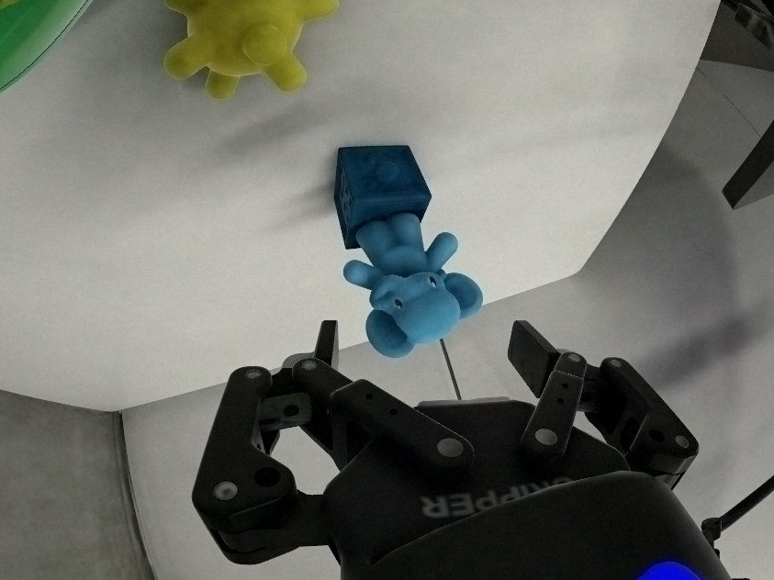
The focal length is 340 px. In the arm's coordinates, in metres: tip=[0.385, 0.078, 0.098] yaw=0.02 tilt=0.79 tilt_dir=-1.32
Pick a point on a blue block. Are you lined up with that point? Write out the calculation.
Blue block: pixel (395, 167)
Where the gripper would land if lowered vertically: (362, 143)
Error right in the image ≈ 0.018 m
Error up in the image ≈ -0.004 m
Image right, in the arm's axes = (cos(yaw), sin(yaw)) = (cos(0.02), sin(0.02)) = (1.000, 0.020)
Image up, in the arm's axes = (-sin(yaw), cos(yaw)) = (-0.020, 1.000)
Move = error right × image right + error up × image up = 0.018 × (1.000, 0.020) + (-0.004) × (-0.020, 1.000) = (0.018, -0.004) m
Target = tip + move = (0.385, 0.078) + (0.018, -0.004) = (0.403, 0.074) m
Distance to move = √(0.018² + (-0.004)²) = 0.018 m
Lined up (within 0.02 m)? 0.018 < 0.02, so yes
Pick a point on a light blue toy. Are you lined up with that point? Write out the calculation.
Light blue toy: pixel (402, 292)
Where the gripper would land if lowered vertically: (362, 143)
Error right in the image ≈ -0.002 m
Error up in the image ≈ -0.013 m
Image right, in the arm's axes = (cos(yaw), sin(yaw)) = (cos(0.02), sin(0.02)) = (1.000, 0.020)
Image up, in the arm's axes = (-sin(yaw), cos(yaw)) = (-0.020, 1.000)
Move = error right × image right + error up × image up = -0.002 × (1.000, 0.020) + (-0.013) × (-0.020, 1.000) = (-0.002, -0.013) m
Target = tip + move = (0.385, 0.078) + (-0.002, -0.013) = (0.383, 0.065) m
Distance to move = √((-0.002)² + (-0.013)²) = 0.013 m
Lined up (within 0.02 m)? 0.013 < 0.02, so yes
